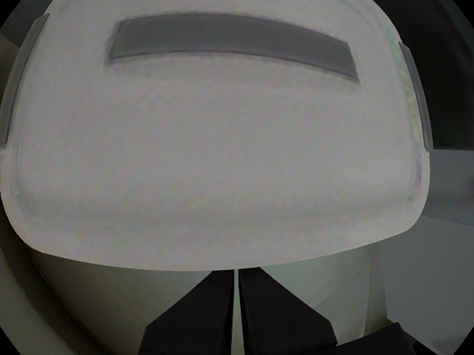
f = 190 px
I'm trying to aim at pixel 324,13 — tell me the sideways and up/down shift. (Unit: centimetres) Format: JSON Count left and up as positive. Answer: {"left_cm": -5.3, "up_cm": 14.5}
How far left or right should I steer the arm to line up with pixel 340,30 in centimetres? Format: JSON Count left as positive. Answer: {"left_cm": -6.2}
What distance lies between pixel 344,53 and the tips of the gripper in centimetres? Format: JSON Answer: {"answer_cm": 12.8}
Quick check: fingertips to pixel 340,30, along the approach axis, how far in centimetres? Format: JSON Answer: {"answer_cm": 1.7}
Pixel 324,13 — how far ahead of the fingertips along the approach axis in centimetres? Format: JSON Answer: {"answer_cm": 2.0}
